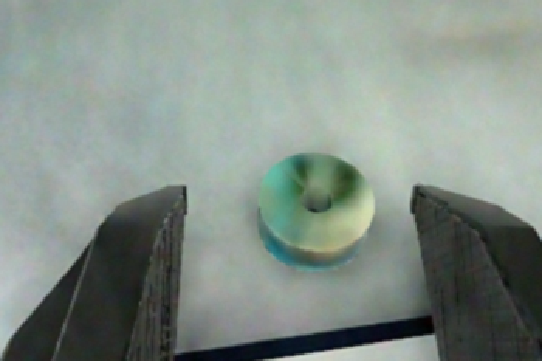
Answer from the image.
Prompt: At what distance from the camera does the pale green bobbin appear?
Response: 109 mm.

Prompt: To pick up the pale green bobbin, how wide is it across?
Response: 20 mm.

